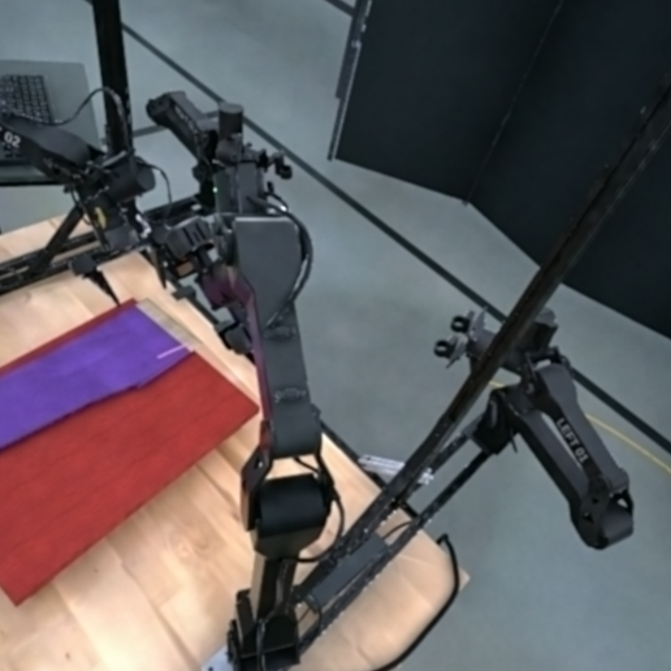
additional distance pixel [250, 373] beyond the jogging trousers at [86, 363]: 7 inches
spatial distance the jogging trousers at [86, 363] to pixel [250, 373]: 12 inches
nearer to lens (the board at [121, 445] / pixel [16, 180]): the board at [121, 445]
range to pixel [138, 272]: 49 inches
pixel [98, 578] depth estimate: 31 inches
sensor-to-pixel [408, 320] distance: 101 inches
